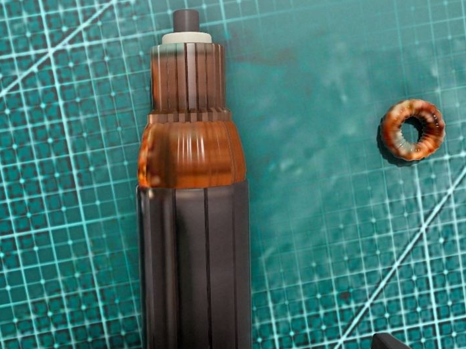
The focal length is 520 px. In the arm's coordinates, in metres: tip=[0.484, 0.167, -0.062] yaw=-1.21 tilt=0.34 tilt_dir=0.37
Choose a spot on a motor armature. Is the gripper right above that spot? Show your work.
Motor armature: at (188, 275)
Where the gripper would land: (214, 333)
Error right in the image ≈ -0.006 m
Error up in the image ≈ 0.015 m
Image right, in the arm's axes = (cos(yaw), sin(yaw)) = (cos(-1.21), sin(-1.21)) = (0.353, -0.936)
Image up, in the arm's axes = (-sin(yaw), cos(yaw)) = (0.936, 0.353)
Move = error right × image right + error up × image up = -0.006 × (0.353, -0.936) + 0.015 × (0.936, 0.353) = (0.012, 0.011) m
Goal = tip + move = (0.484, 0.167) + (0.012, 0.011) = (0.496, 0.178) m
Length of the move = √(0.012² + 0.011²) = 0.016 m
Lined up (within 0.02 m)? 0.016 < 0.02, so yes
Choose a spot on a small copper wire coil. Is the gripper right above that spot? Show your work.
Small copper wire coil: at (402, 112)
Where the gripper would land: (214, 333)
Error right in the image ≈ 0.055 m
Error up in the image ≈ 0.052 m
Image right, in the arm's axes = (cos(yaw), sin(yaw)) = (cos(-1.21), sin(-1.21)) = (0.353, -0.936)
Image up, in the arm's axes = (-sin(yaw), cos(yaw)) = (0.936, 0.353)
Move = error right × image right + error up × image up = 0.055 × (0.353, -0.936) + 0.052 × (0.936, 0.353) = (0.068, -0.033) m
Goal = tip + move = (0.484, 0.167) + (0.068, -0.033) = (0.552, 0.134) m
Length of the move = √(0.068² + (-0.033)²) = 0.076 m
Lined up (within 0.02 m)? 0.076 ≥ 0.02, so no
